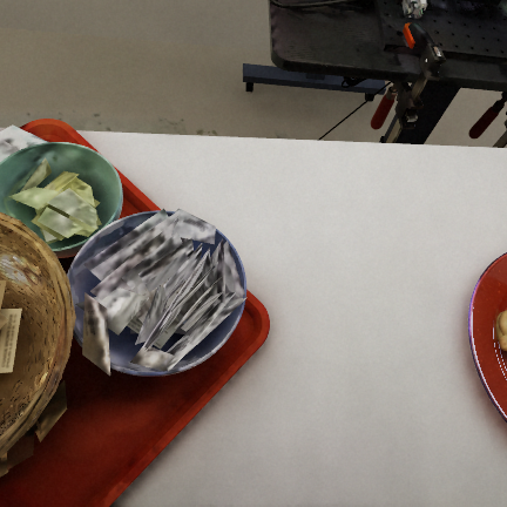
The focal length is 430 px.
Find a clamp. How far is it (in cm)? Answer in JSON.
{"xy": [406, 119], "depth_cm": 67.4}
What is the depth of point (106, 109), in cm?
159.1
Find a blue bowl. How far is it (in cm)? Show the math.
Pixel: (195, 282)
Opposite edges: (150, 211), (166, 375)
Size in pixels = √((166 − 150)² + (375 − 211)²) = 165 px
True size ≈ 15.1 cm
Distance = focal length × true size / size in pixels = 430 × 15.1 / 165 = 39.4 cm
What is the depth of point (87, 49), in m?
1.688
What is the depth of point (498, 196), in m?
0.589
